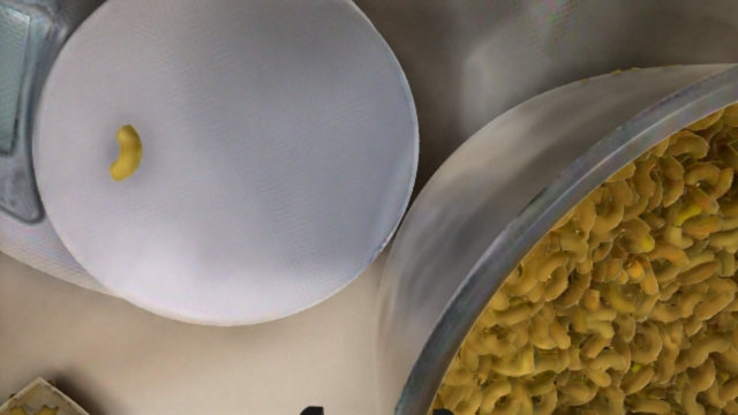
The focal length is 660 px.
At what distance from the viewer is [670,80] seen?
0.16m

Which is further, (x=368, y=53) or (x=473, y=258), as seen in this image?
(x=368, y=53)

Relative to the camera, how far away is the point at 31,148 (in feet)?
0.60

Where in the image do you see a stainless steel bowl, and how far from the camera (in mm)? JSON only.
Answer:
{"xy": [418, 319], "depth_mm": 159}

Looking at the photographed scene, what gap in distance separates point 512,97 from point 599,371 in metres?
0.11

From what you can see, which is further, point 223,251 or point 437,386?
point 223,251

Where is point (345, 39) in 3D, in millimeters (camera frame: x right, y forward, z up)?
(-7, 186, 47)

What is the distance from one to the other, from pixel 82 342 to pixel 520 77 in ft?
0.60

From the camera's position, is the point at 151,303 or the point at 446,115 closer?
the point at 151,303

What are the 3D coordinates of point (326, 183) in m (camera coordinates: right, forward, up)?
(-0.013, 0.201, 0.007)

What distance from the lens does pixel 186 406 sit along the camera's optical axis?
25.2 centimetres

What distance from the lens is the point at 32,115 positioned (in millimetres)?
180

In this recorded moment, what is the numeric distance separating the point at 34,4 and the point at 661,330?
0.778 feet

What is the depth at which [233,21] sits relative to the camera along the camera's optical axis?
6.95 inches

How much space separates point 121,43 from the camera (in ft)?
0.56

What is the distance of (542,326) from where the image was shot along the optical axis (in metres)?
0.23

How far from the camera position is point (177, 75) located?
178 mm

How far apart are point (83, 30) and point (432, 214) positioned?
0.339 ft
